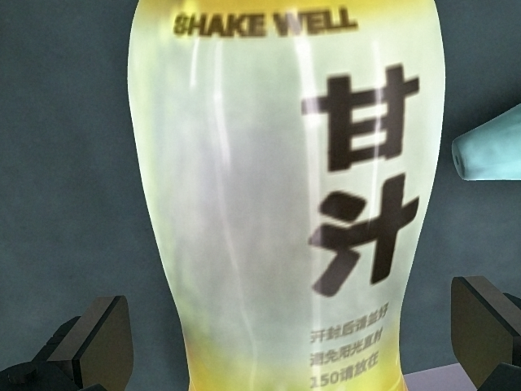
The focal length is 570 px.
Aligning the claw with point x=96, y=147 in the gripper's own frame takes 6 cm to the left and 4 cm up.
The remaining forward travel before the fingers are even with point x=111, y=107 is 2 cm.
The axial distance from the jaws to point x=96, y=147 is 3 cm.
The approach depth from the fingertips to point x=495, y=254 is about 4 cm.
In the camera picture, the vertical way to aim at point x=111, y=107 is up.
